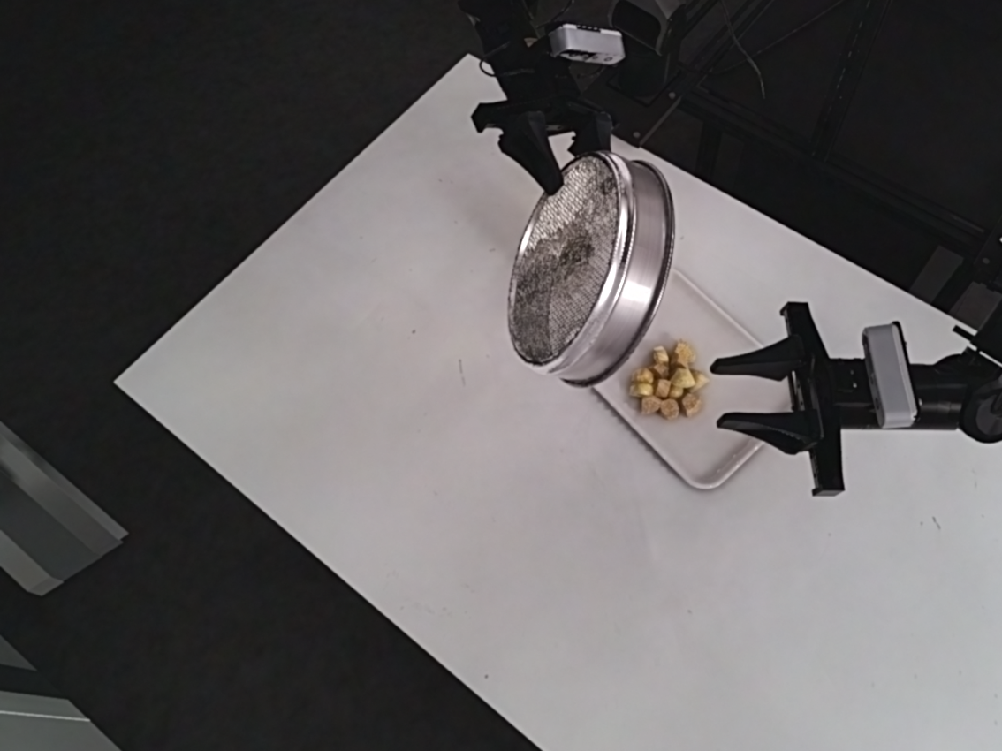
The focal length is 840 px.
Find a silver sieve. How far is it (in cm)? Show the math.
Pixel: (647, 196)
Opposite edges: (555, 376), (627, 159)
Size in pixels = √((627 − 555)² + (376 − 159)²) = 229 px
Actual size ≈ 18.7 cm
Depth = focal length × actual size / size in pixels = 840 × 18.7 / 229 = 68.6 cm
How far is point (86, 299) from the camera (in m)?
1.982
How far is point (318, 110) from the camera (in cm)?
227.0
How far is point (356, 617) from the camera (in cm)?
160.9
